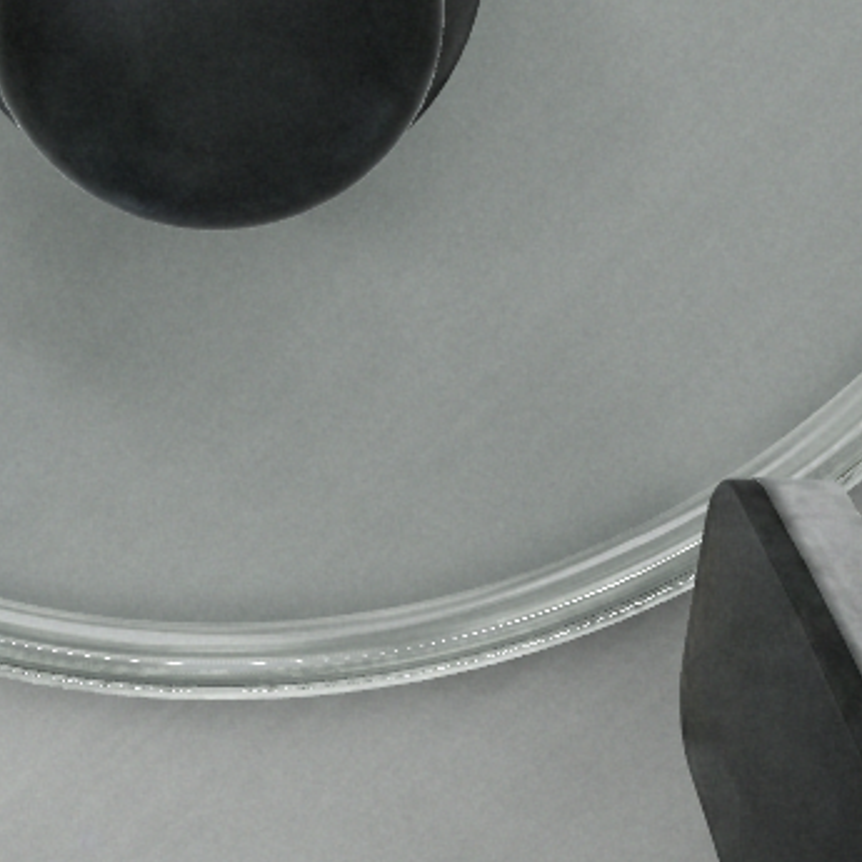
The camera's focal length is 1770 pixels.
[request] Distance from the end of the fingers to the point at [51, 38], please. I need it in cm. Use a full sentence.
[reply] Right now, the point at [51, 38] is 7 cm from the gripper tips.
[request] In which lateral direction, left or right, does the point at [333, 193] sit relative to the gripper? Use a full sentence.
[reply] With the gripper as reference, the point at [333, 193] sits to the right.
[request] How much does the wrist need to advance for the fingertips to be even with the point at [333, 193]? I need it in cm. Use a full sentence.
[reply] The axial distance from the jaws to the point at [333, 193] is 7 cm.
